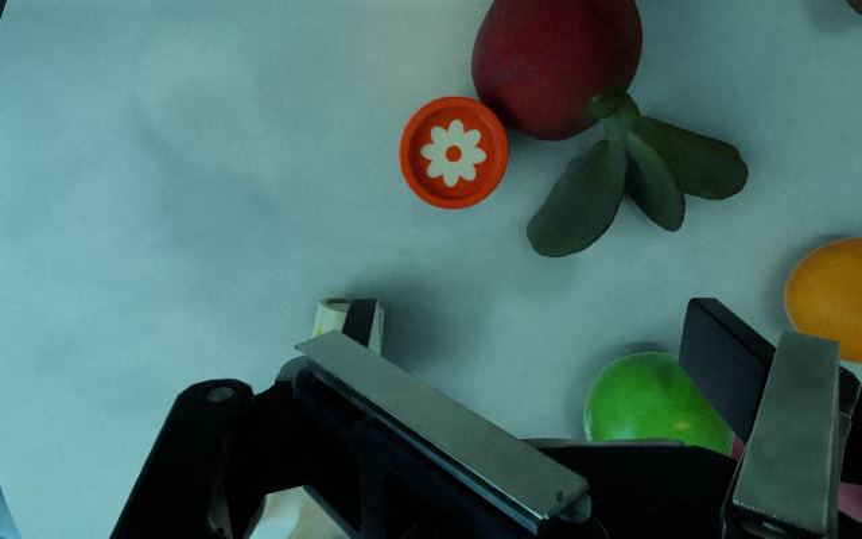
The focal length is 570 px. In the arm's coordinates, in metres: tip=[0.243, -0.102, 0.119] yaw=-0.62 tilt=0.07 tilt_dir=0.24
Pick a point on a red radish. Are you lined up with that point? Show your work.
Red radish: at (547, 96)
Going straight down, the gripper lands at: (459, 201)
Gap right in the picture ~ 0.031 m
Gap up in the picture ~ 0.060 m
Picture right, in the arm's axes = (cos(yaw), sin(yaw)) = (cos(-0.62), sin(-0.62)) = (0.814, -0.581)
Picture up, in the arm's axes = (-sin(yaw), cos(yaw)) = (0.581, 0.814)
Move = gap right * picture right + gap up * picture up = 0.031 * (0.814, -0.581) + 0.060 * (0.581, 0.814) = (0.060, 0.031) m
Target = tip + move = (0.243, -0.102) + (0.060, 0.031) = (0.303, -0.071) m
Distance to move = sqrt(0.060**2 + 0.031**2) = 0.068 m
Lined up (within 0.02 m)? 0.068 >= 0.02, so no
